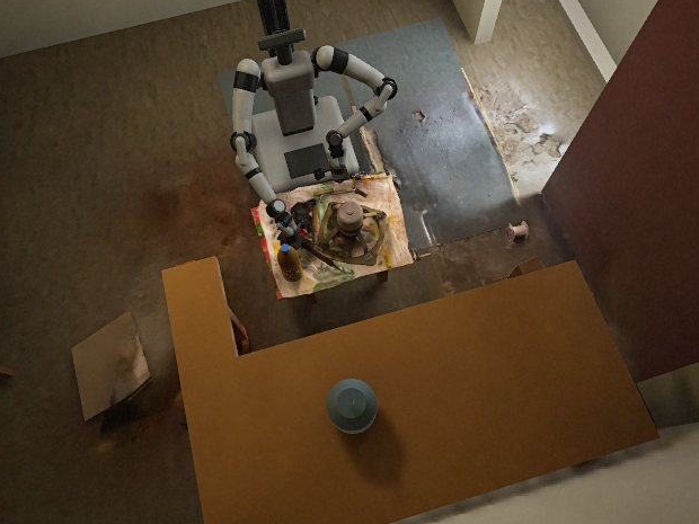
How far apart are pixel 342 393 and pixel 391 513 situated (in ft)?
1.190

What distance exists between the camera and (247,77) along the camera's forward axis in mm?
2014

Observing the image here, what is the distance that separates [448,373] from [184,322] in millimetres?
834

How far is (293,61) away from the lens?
6.959ft

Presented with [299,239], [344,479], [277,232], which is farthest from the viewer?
[277,232]

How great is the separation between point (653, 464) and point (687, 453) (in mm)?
92

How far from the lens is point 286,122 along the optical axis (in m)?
2.408

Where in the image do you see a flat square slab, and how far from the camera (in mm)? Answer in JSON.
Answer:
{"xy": [114, 381], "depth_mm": 2449}

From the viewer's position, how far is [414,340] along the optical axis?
167.1cm

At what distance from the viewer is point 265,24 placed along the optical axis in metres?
2.033

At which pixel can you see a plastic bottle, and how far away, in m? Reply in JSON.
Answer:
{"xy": [292, 267], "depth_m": 2.137}

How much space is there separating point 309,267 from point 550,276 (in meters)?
1.004

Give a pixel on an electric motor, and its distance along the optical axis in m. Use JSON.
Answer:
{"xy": [338, 224], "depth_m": 2.231}

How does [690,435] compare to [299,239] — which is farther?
[299,239]

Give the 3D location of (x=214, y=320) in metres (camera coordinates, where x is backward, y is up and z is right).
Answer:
(-1.714, -0.185, -0.425)

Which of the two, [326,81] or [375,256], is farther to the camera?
[326,81]

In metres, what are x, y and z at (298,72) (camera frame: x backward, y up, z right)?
(-2.114, 0.737, -0.200)

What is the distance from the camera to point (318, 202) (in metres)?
2.425

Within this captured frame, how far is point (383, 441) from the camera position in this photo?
156.7 cm

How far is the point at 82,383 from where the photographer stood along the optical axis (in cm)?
245.0
